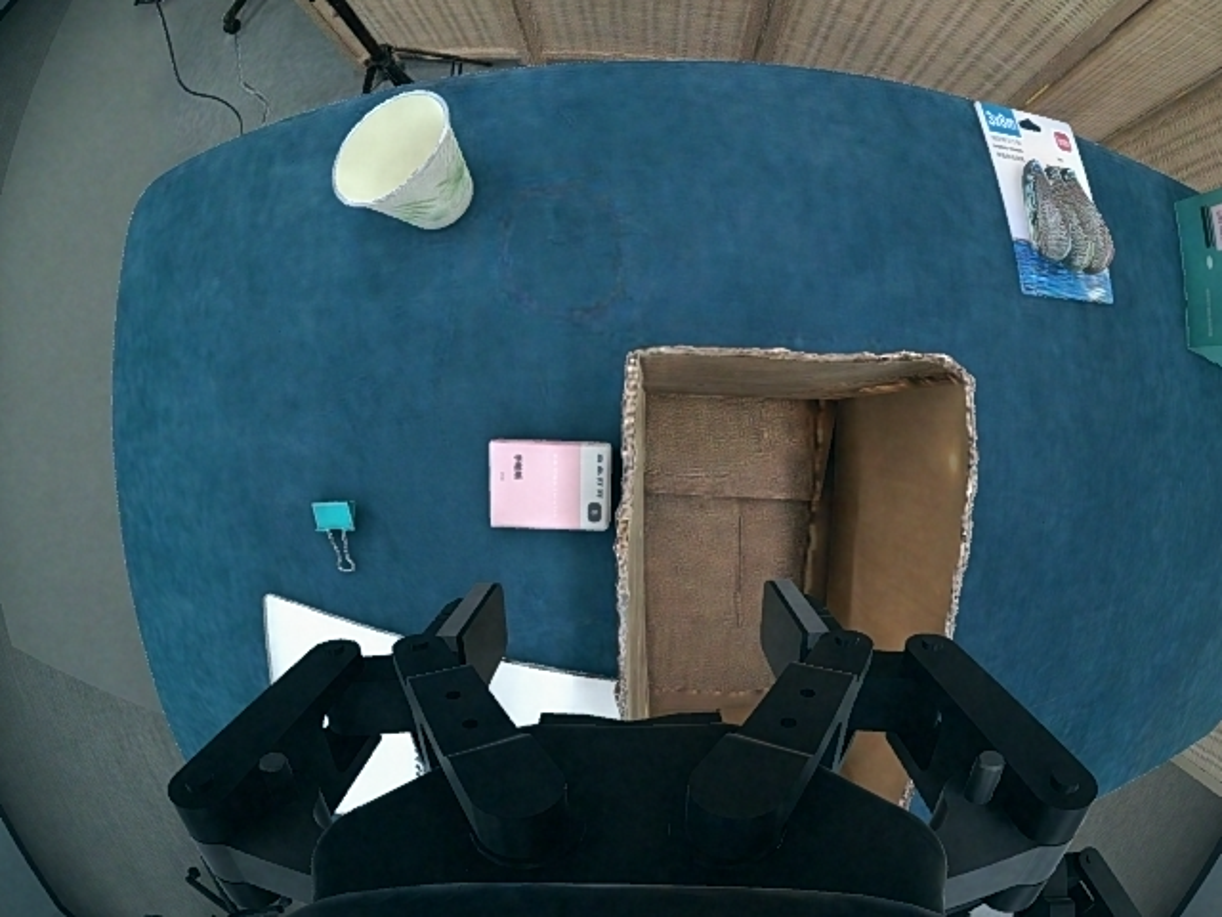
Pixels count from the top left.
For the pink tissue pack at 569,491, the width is 3 in.
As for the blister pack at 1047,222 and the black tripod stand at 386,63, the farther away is the black tripod stand.
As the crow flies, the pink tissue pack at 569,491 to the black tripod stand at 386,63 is 32 in.
